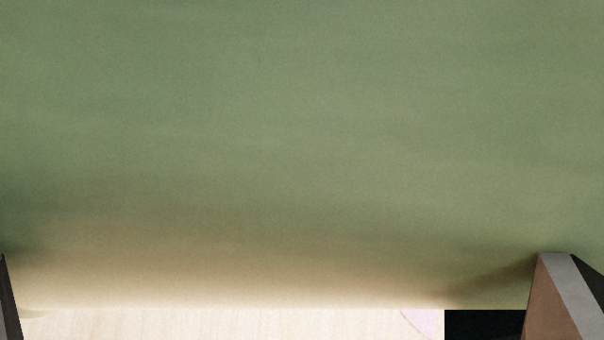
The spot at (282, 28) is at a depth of 11.6cm.
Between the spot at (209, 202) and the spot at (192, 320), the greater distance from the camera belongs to the spot at (192, 320).
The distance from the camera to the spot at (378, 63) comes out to 11.8cm.
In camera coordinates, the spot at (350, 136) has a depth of 12.4cm.
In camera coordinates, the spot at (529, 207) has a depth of 13.3cm.
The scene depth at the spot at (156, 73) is 11.9cm.
